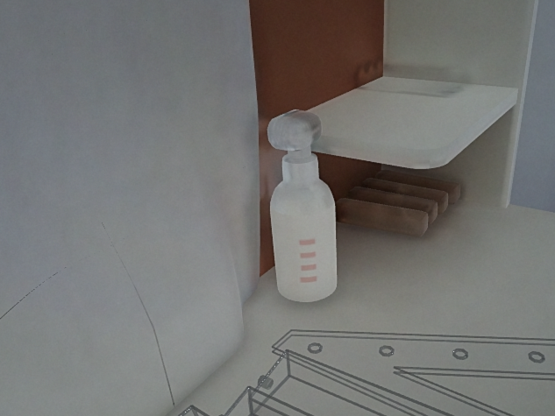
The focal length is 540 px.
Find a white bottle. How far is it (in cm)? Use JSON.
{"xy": [314, 250], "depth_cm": 33.5}
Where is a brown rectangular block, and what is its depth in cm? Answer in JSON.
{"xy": [394, 220], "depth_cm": 42.8}
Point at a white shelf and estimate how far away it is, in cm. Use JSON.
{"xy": [420, 132], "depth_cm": 33.3}
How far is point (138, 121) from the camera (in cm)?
25.2
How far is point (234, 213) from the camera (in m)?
0.329
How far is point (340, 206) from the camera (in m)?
0.447
